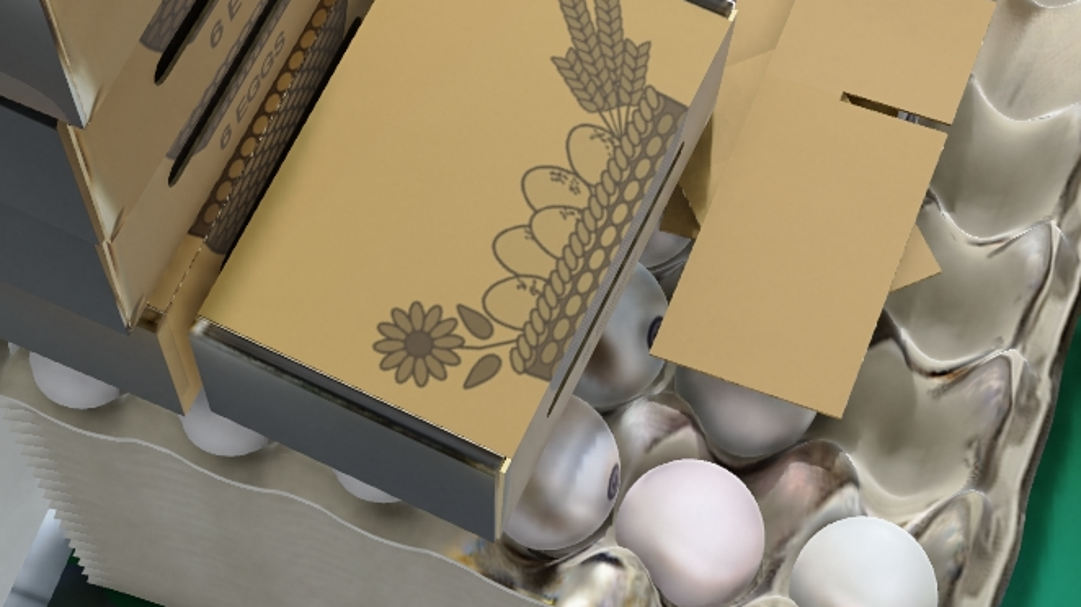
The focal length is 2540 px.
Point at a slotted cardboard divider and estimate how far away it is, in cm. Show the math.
Position in the image: (805, 162)
Endpoints: (735, 145), (917, 214)
Span in the image = √((917 - 735)² + (214 - 145)²) = 195 px
True span ≈ 5.7 cm
Depth = focal length × true span / span in the image = 2540 × 5.7 / 195 = 74.2 cm
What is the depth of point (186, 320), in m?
0.685
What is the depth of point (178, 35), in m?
0.605
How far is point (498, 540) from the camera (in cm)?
72.1
